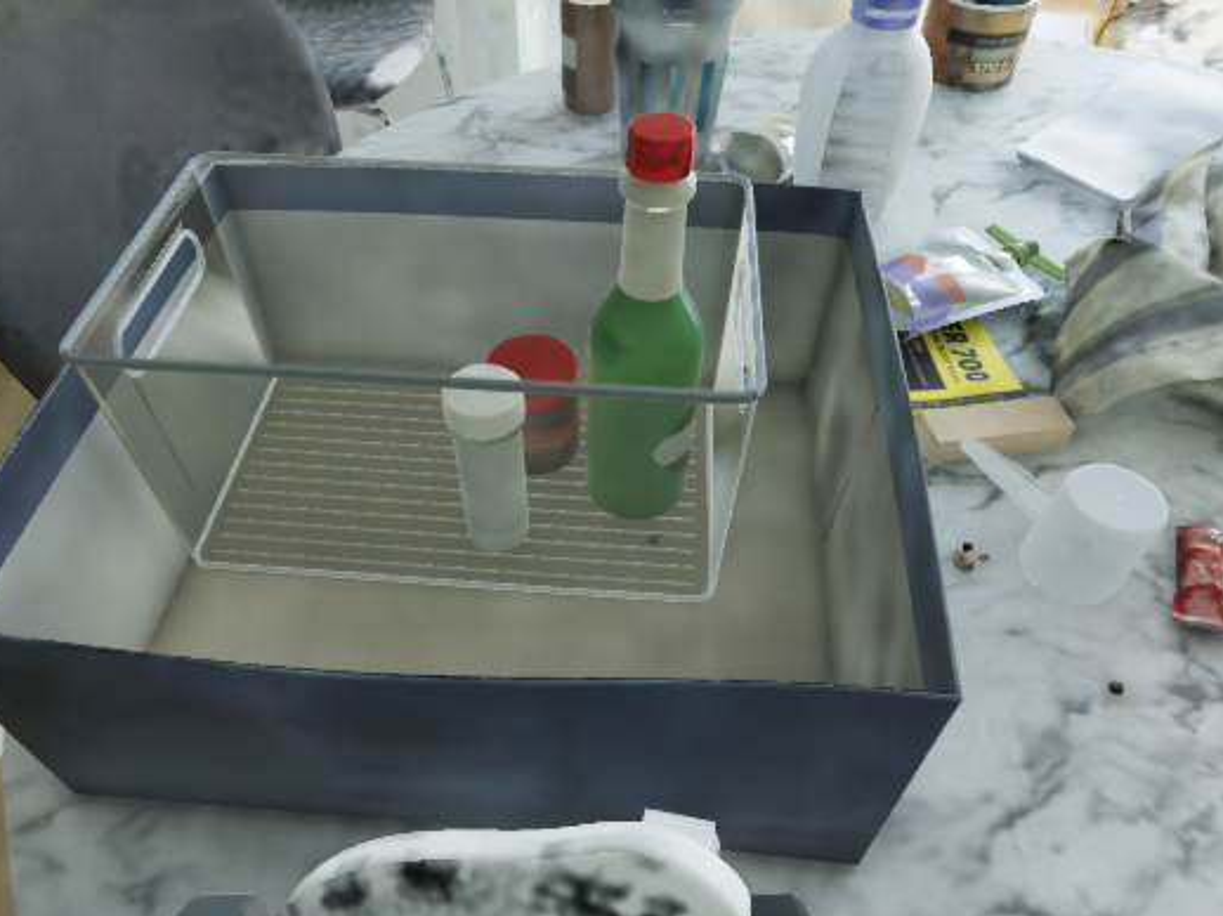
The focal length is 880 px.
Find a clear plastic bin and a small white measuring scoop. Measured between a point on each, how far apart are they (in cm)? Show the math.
Clear plastic bin: pixel (393, 482), depth ≈ 35.0 cm
Small white measuring scoop: pixel (1103, 525), depth ≈ 37.0 cm
Offset in the image plane ≈ 29.5 cm
Depth offset = 37.0 − 35.0 = 2.0 cm
Straight-line distance = √(offset in the image plane² + depth offset²) = √(29.5² + 2.0²) = 29.6 cm
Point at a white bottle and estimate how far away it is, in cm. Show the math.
Location: (844, 83)
Edge pixels: (798, 94), (917, 134)
Size in the image = √((917 − 798)² + (134 − 94)²) = 126 px
Physical size ≈ 7.8 cm
Distance = focal length × physical size ÷ size in the image = 880 × 7.8 ÷ 126 = 54.5 cm
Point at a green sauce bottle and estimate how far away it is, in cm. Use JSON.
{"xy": [645, 329], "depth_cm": 34.4}
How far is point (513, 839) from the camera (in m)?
0.07
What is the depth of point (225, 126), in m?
0.86
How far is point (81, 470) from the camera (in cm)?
33.6
